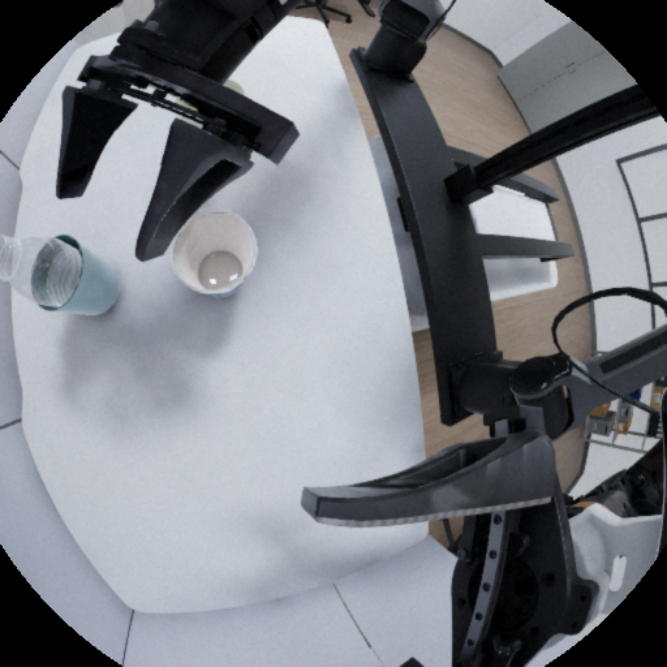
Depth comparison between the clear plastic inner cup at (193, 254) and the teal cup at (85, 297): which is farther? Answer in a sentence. Out of the clear plastic inner cup at (193, 254) and the teal cup at (85, 297), the one further from the camera is the clear plastic inner cup.
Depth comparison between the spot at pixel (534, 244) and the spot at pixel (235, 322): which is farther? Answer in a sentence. Out of the spot at pixel (534, 244) and the spot at pixel (235, 322), the one further from the camera is the spot at pixel (534, 244).
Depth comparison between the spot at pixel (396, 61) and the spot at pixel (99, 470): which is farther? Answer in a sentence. Out of the spot at pixel (396, 61) and the spot at pixel (99, 470), the one further from the camera is the spot at pixel (396, 61).
